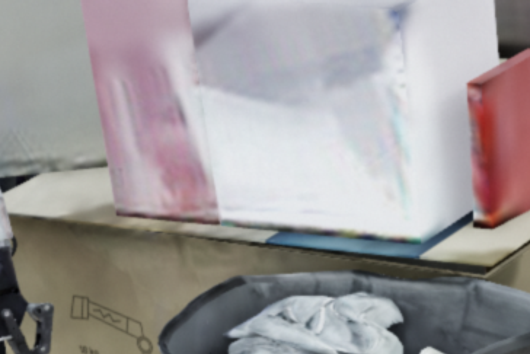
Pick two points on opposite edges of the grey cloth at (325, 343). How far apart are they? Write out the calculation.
Actual span ≈ 19.0 cm
Edge pixels: (230, 346), (400, 341)
Span in the image = √((400 - 230)² + (346 - 341)²) = 170 px
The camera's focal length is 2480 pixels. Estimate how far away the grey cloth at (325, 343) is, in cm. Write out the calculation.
Depth = focal length × actual span / span in the image = 2480 × 19.0 / 170 = 277.2 cm
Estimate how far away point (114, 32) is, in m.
2.890
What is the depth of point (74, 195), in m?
3.109
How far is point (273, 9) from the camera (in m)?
2.732
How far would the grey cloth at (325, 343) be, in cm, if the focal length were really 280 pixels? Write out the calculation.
Depth = focal length × actual span / span in the image = 280 × 19.0 / 170 = 31.3 cm
